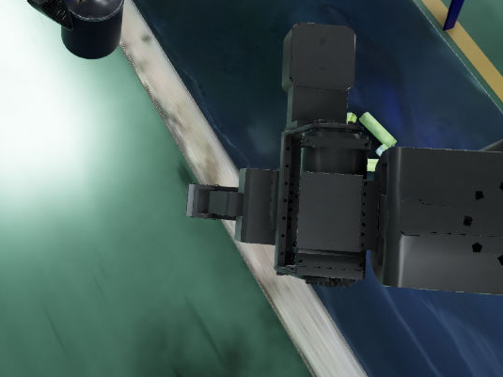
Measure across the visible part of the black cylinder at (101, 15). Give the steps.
Real span ~ 5.5 cm
Edge pixels: (70, 15), (123, 15)
Apparent span = 123 - 70 = 53 px
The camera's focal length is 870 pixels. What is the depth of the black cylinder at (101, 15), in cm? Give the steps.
Depth = focal length * real span / apparent span = 870 * 5.5 / 53 = 90.3 cm
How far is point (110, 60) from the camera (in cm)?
102.7
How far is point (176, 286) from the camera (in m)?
0.89
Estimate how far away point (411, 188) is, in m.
0.47
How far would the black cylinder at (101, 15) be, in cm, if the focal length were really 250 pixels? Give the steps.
Depth = focal length * real span / apparent span = 250 * 5.5 / 53 = 25.9 cm
